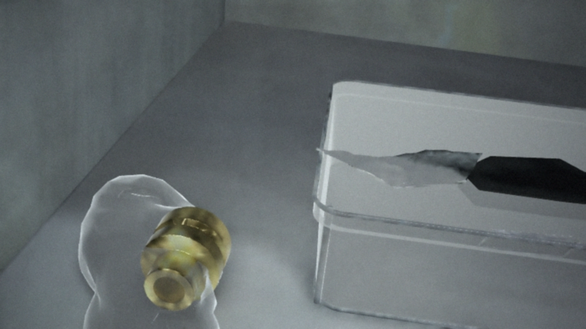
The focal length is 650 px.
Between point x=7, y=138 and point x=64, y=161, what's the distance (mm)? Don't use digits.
forty-six millimetres
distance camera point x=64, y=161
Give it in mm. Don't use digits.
two hundred fifty-eight millimetres
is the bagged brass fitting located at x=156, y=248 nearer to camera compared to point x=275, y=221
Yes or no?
yes
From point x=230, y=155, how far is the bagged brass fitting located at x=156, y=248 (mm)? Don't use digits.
one hundred nine millimetres
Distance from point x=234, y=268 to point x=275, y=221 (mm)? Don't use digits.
thirty-five millimetres
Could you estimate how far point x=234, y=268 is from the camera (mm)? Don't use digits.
two hundred thirty-two millimetres
